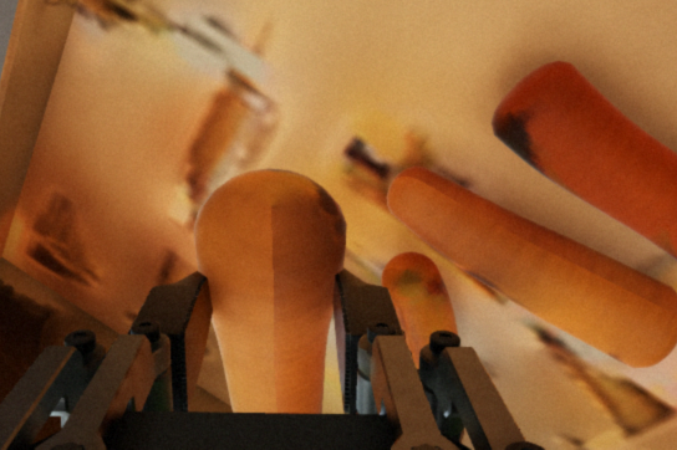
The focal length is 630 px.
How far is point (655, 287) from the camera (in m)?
0.264
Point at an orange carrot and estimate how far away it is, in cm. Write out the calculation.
Position in the image: (271, 312)
Edges: (209, 289), (333, 291)
Apparent span = √((333 − 209)² + (291 − 289)²) = 124 px
Physical span ≈ 3.6 cm
Depth = focal length × physical span / apparent span = 630 × 3.6 / 124 = 18.3 cm
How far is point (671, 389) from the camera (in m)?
0.303
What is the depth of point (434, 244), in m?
0.270
